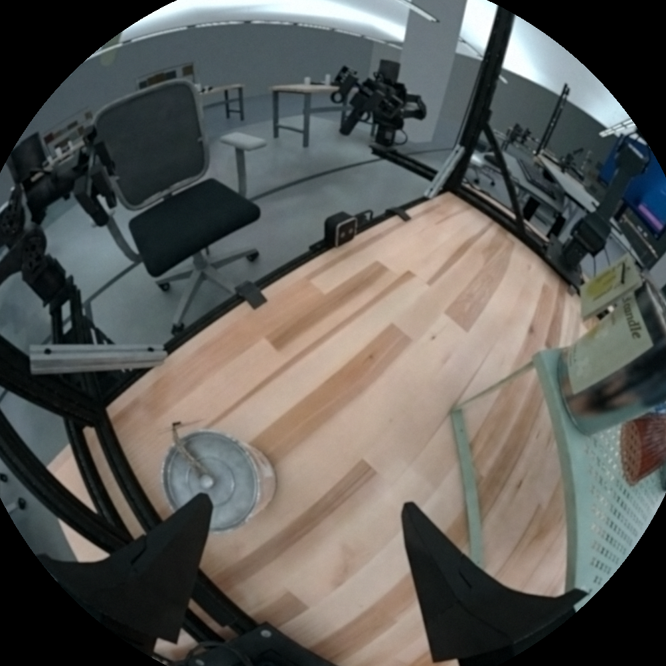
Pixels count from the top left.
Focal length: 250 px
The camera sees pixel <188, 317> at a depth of 123.2 centimetres.
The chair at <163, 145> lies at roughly 71.5 centimetres from the camera.
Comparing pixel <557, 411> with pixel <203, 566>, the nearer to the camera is pixel <557, 411>.
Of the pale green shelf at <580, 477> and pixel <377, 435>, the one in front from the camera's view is the pale green shelf at <580, 477>.
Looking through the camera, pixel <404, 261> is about 39.0 centimetres away.
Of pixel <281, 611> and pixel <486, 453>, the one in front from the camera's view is pixel <281, 611>.
